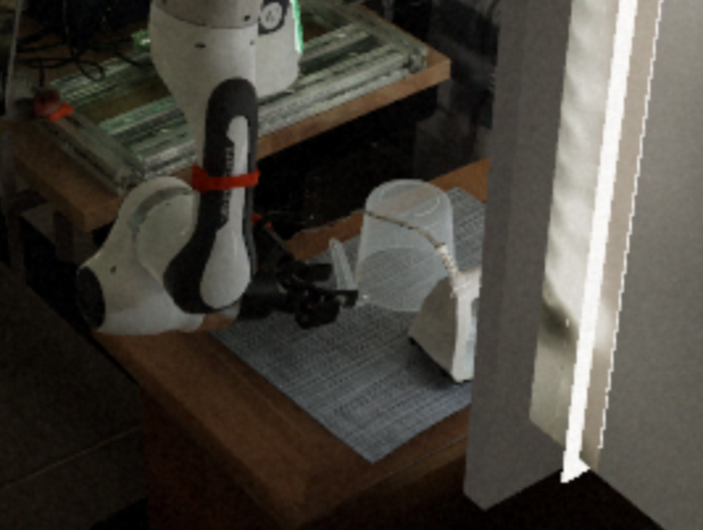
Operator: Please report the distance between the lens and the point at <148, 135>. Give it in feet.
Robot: 7.3 feet
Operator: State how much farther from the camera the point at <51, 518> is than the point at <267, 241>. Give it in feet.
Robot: 2.5 feet
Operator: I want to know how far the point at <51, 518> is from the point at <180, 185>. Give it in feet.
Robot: 3.2 feet
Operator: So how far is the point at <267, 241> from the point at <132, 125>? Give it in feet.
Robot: 1.2 feet
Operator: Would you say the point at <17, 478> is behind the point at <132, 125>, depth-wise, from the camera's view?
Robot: yes
